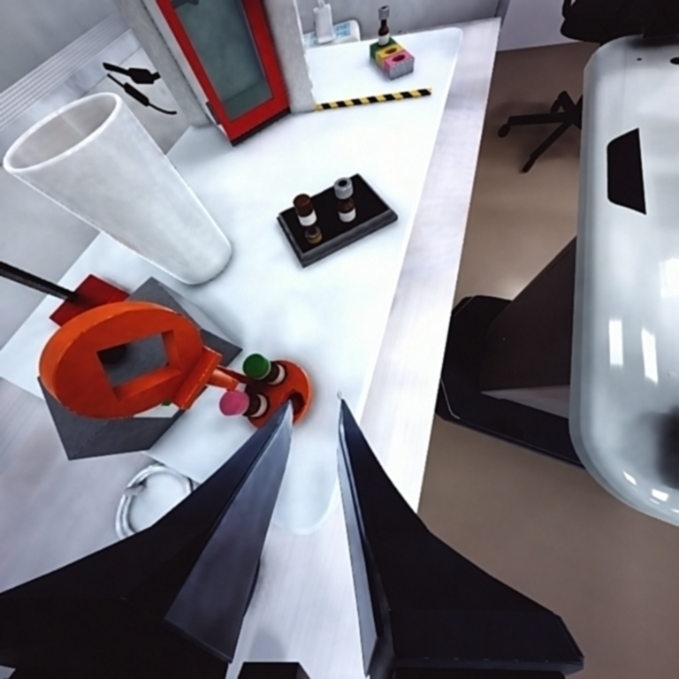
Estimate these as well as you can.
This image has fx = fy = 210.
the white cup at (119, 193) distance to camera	14.4 cm
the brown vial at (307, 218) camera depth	19.2 cm
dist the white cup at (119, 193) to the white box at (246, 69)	29.2 cm
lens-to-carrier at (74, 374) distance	5.4 cm
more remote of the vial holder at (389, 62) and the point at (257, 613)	the vial holder at (389, 62)
